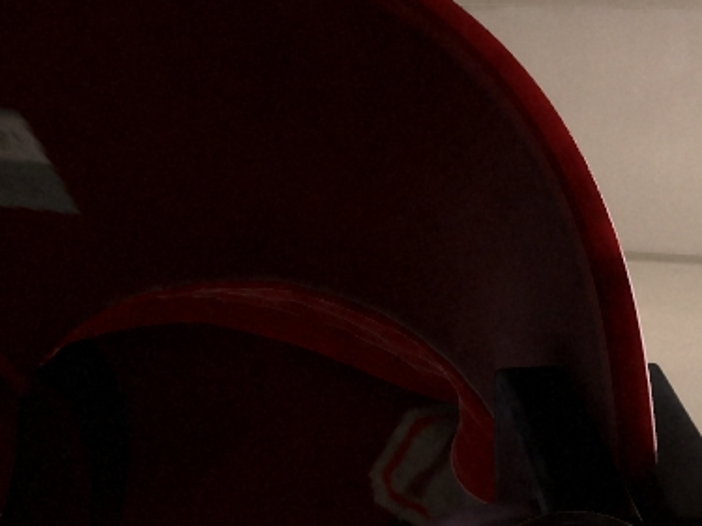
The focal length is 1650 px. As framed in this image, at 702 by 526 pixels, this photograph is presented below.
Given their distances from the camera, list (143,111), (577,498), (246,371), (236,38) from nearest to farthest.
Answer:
(577,498), (236,38), (143,111), (246,371)

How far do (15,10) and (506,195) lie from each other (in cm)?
6.8

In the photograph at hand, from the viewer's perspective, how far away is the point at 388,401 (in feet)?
0.822

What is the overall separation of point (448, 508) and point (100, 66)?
0.093m

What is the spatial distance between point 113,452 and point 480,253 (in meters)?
0.127

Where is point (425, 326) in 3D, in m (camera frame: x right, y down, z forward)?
(0.010, 0.008, 0.219)

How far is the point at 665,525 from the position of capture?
136 millimetres

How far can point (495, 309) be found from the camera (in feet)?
0.628

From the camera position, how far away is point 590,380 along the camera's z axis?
0.510 ft

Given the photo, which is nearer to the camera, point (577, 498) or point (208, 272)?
point (577, 498)

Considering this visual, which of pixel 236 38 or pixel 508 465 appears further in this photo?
pixel 236 38

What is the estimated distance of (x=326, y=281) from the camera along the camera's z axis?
229mm

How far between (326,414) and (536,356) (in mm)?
82

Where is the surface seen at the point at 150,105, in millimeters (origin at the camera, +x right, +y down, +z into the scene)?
(-26, -20, 211)

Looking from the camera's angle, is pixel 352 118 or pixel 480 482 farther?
pixel 480 482

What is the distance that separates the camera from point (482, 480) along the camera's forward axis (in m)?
0.231

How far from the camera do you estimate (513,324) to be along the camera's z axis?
186mm

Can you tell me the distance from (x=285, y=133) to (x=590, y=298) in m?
0.063

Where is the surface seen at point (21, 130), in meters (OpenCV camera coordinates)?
(-0.045, -0.018, 0.223)

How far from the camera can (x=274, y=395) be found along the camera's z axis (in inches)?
10.36

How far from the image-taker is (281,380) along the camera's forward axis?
26.2cm

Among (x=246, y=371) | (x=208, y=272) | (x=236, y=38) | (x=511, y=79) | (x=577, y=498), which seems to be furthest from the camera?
(x=246, y=371)
